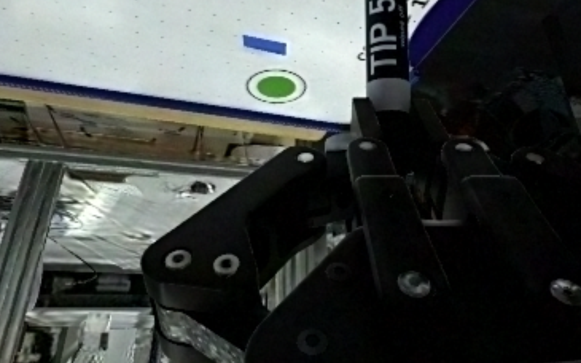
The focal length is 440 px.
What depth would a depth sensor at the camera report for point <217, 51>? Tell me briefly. From where the picture was taken, point <217, 51> is about 19 inches away.
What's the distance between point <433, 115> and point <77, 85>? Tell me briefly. The distance from point <433, 115> to point <77, 85> is 21 inches.
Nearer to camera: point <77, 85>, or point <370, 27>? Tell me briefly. Looking at point <77, 85> and point <370, 27>, what sits nearer the lens is point <370, 27>.
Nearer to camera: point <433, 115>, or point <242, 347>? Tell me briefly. Out of point <433, 115> and point <242, 347>, closest to the camera is point <242, 347>.
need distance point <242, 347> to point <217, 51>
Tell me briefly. Straight-line distance, point <242, 347> to point <217, 51>: 18 inches.
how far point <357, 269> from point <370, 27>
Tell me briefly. A string stretched from point <357, 269> to point <370, 27> would measure 4 inches.
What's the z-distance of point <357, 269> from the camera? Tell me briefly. Point <357, 269> has a depth from the camera of 4 inches.
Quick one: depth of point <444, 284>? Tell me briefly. Seen from the camera, point <444, 284> lies at a depth of 3 inches.
